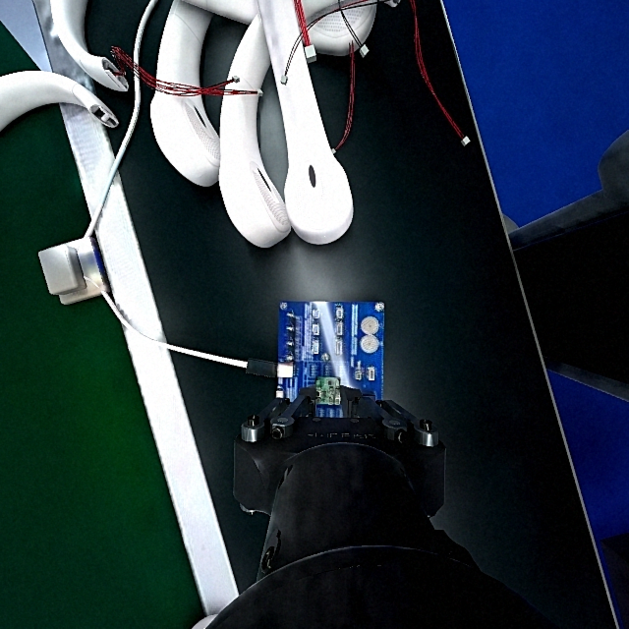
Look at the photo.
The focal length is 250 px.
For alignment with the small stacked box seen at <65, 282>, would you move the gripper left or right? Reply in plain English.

From the hand's current position, the small stacked box seen at <65, 282> is to the left.

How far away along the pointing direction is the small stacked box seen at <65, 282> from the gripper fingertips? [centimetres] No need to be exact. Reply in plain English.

In the gripper's forward direction, the gap from the tips to the small stacked box seen at <65, 282> measures 1 cm.

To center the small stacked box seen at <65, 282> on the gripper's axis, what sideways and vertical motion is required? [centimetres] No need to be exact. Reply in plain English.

To center the small stacked box seen at <65, 282> on the tool axis, the gripper moves 25 cm left and 10 cm up.

